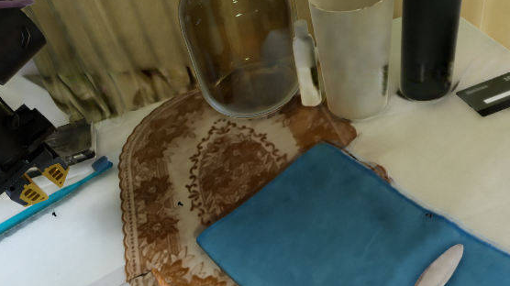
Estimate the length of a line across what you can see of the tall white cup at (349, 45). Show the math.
Actual size ~ 7.9 cm
Endpoints: (316, 45), (390, 45)
Apparent size = 390 - 316 = 74 px
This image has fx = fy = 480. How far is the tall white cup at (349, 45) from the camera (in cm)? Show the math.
Depth = focal length * actual size / apparent size = 480 * 7.9 / 74 = 51.2 cm
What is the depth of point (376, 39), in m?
0.504
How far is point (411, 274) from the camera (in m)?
0.424
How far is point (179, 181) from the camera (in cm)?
58.7
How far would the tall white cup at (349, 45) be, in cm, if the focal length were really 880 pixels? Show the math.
Depth = focal length * actual size / apparent size = 880 * 7.9 / 74 = 93.9 cm
